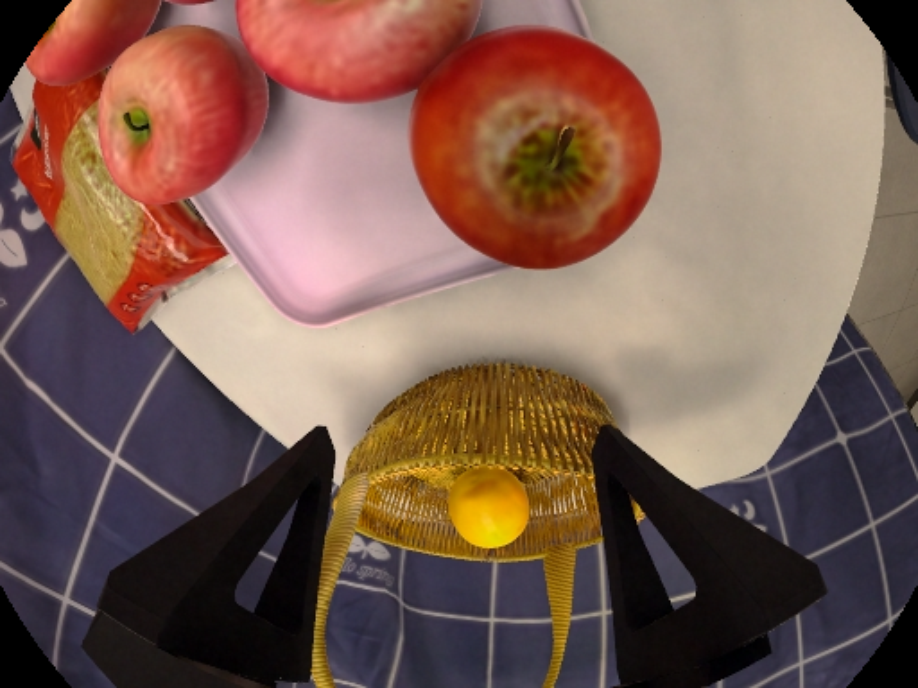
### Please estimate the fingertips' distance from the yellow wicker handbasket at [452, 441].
9.0 cm

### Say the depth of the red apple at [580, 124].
7.7 cm

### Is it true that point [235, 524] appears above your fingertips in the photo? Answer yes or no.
no

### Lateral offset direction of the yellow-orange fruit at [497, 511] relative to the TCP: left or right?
right

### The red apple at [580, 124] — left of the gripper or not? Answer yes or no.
no

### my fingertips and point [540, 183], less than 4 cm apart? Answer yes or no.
no

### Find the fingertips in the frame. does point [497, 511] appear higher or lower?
lower

